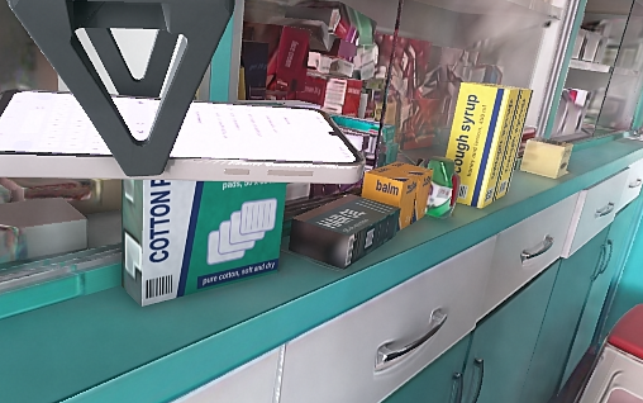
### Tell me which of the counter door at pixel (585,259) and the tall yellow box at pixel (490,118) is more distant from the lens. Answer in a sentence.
The counter door is deeper.

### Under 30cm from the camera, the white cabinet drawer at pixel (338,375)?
no

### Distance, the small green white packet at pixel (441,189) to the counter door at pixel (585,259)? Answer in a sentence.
They're about 101.1cm apart.

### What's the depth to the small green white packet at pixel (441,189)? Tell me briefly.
Maybe 68.1cm.

